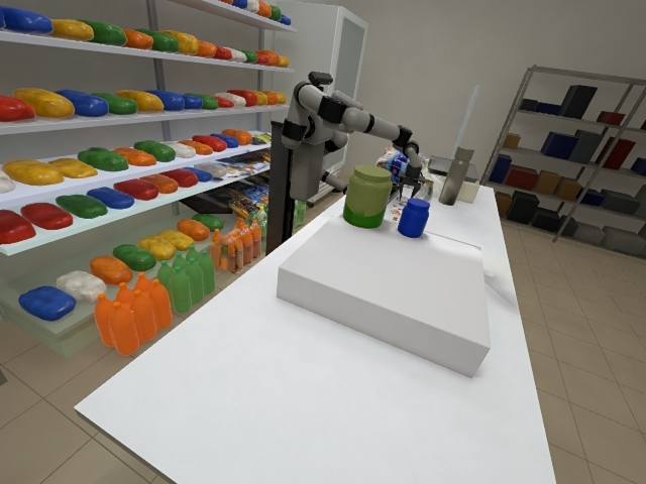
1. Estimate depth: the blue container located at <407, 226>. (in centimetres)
80.0
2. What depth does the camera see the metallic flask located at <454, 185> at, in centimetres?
129.4
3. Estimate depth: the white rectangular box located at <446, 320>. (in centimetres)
54.7
